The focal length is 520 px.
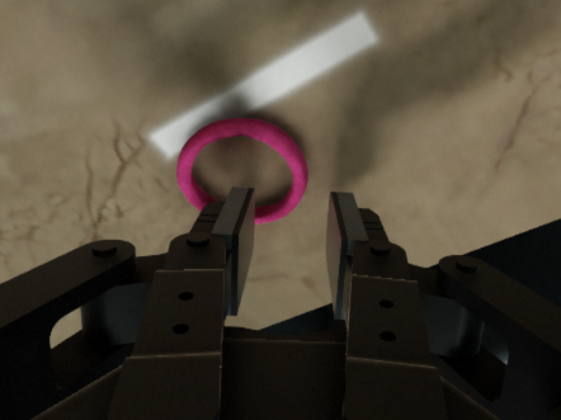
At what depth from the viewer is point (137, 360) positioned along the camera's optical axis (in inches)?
2.70

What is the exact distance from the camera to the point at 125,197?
18.0 cm

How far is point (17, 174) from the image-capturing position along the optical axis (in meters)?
0.176

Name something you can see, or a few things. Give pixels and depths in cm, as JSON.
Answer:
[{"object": "pink ring", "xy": [293, 150], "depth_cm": 15.4}]

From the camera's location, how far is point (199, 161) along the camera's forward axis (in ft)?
0.549

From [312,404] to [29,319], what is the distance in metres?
0.050

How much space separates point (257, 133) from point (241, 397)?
0.295 ft

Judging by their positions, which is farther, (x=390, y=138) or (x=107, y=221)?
(x=107, y=221)

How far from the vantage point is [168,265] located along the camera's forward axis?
10.7 cm

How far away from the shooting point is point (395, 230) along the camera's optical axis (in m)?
0.183

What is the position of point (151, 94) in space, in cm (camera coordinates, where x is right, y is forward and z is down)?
(-3.7, 15.2, -3.4)

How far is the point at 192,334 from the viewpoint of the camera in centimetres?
7.8

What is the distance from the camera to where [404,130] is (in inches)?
6.07

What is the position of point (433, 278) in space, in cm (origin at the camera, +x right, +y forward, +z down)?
(3.5, 11.6, 1.5)

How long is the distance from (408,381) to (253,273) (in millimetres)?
139

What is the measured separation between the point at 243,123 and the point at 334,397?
0.094m
